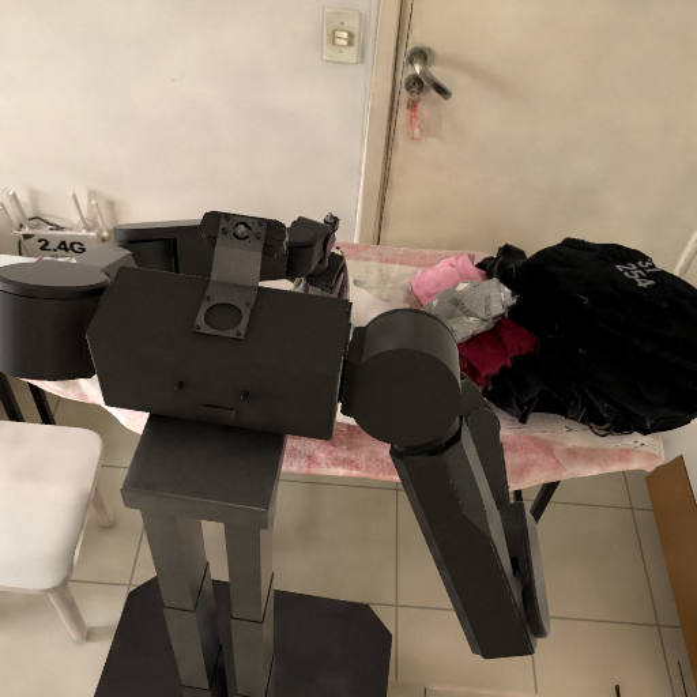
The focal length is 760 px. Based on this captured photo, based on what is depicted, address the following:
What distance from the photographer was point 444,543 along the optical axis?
0.890 metres

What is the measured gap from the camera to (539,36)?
164.4 centimetres

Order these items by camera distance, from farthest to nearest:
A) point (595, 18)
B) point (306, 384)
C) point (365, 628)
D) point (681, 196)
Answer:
point (681, 196), point (365, 628), point (595, 18), point (306, 384)

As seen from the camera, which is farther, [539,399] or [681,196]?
[681,196]

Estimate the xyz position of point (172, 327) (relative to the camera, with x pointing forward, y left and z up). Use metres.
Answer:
(0.786, 0.181, 0.022)

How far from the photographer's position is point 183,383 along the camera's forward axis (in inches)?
31.59

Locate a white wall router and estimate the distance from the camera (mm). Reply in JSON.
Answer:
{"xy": [61, 247], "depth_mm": 2133}

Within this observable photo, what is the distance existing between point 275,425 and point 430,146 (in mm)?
1208

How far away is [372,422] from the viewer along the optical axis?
82.2cm

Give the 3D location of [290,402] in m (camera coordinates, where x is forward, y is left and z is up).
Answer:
(0.804, 0.061, -0.057)

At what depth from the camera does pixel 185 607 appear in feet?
3.395

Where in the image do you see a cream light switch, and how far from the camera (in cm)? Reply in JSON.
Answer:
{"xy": [346, 53], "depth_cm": 168.5}

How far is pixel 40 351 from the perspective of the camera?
802 mm

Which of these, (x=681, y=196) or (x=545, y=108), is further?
(x=681, y=196)

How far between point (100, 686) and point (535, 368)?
1112mm

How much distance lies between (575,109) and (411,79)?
389mm

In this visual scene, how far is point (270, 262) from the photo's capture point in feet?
4.100

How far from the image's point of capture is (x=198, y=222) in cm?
120.9

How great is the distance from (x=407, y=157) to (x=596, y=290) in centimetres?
63.0

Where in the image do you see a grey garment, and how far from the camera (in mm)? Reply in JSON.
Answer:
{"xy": [459, 316], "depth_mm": 1516}

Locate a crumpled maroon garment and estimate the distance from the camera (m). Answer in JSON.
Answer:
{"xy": [477, 357], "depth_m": 1.438}
